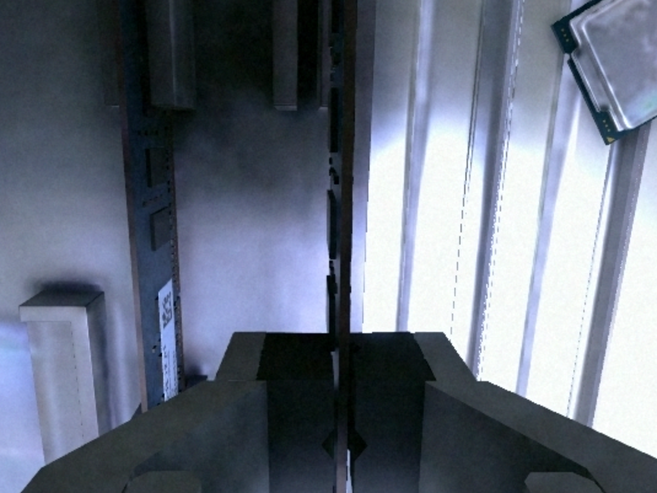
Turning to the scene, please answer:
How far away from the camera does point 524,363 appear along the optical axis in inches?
6.05

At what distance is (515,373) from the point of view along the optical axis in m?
0.151

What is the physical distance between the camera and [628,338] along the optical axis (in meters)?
0.150

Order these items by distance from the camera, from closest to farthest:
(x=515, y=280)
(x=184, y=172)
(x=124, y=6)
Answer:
(x=124, y=6) < (x=184, y=172) < (x=515, y=280)

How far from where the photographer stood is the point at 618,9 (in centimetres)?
12.1

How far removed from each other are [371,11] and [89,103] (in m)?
0.075

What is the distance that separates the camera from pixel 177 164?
0.400ft

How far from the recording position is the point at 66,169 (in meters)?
0.121

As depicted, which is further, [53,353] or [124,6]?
[53,353]

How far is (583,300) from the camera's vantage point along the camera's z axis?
0.146 meters

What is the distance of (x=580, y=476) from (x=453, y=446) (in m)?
0.016

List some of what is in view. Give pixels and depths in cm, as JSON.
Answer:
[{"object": "silver cpu chip", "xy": [624, 36], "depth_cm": 12.3}, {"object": "ram stick", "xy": [342, 268], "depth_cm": 5.8}]

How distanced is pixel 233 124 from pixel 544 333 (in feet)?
0.368

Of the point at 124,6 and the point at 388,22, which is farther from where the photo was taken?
the point at 388,22

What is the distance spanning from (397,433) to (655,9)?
0.423 feet

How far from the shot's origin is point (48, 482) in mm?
37

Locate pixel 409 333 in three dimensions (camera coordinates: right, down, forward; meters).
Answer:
(0.012, 0.013, 0.069)

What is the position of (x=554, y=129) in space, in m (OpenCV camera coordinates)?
(0.065, -0.034, 0.137)
